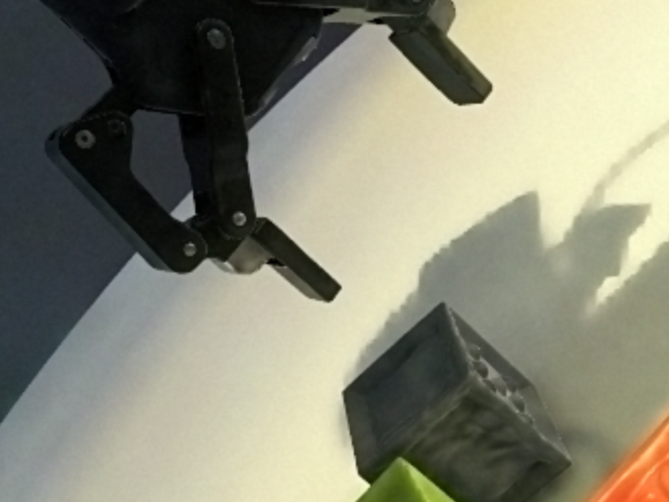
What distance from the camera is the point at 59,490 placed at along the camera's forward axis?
0.781 m

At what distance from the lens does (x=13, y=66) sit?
1.152 metres

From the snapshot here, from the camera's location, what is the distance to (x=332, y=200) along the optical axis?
766 mm

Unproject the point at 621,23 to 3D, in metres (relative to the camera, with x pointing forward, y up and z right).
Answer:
(0.614, 0.123, 0.154)

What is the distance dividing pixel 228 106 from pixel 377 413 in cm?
12.8

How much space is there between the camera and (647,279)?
0.441m

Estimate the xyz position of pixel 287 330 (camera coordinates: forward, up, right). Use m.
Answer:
(0.673, -0.046, -0.027)

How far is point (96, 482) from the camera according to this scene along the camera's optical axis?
29.09 inches

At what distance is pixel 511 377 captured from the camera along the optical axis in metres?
0.438

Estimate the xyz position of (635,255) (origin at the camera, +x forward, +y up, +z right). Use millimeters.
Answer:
(458, -2, 120)

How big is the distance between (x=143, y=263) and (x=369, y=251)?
1.347 feet

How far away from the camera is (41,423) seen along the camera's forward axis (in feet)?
3.026

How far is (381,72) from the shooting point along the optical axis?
0.879 meters

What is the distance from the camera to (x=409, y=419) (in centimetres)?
39.4
